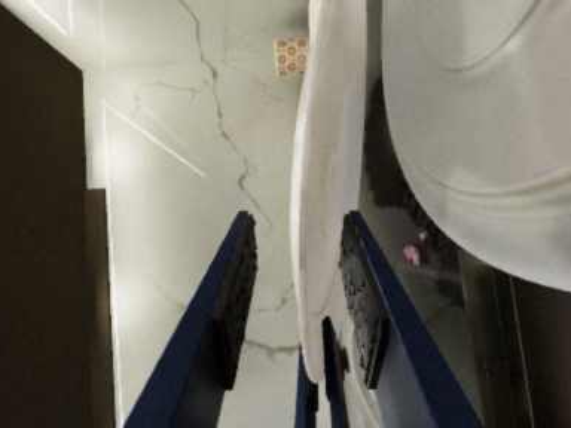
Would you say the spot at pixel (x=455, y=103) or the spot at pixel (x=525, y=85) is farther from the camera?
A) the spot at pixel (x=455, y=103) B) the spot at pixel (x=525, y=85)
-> A) the spot at pixel (x=455, y=103)
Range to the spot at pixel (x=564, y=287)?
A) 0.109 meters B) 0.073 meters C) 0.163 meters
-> A) 0.109 meters
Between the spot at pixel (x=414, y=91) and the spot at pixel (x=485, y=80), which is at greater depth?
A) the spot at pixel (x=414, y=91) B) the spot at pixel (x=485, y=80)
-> A) the spot at pixel (x=414, y=91)
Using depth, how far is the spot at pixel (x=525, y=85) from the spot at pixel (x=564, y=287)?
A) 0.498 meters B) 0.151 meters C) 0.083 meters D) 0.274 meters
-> C) 0.083 meters
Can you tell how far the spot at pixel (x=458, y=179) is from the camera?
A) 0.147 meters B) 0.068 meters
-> A) 0.147 meters
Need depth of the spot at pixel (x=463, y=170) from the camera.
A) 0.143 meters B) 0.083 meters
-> A) 0.143 meters
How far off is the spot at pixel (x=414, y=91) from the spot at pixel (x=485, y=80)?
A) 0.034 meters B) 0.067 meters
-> B) 0.067 meters
